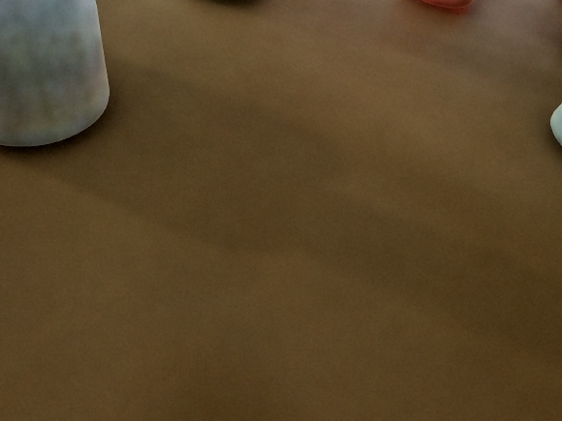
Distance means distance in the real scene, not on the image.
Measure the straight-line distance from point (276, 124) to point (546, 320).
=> Just about 6.3 centimetres.
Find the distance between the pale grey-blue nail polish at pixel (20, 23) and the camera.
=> That's 5.3 centimetres.
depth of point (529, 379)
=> Approximately 6.9 centimetres.
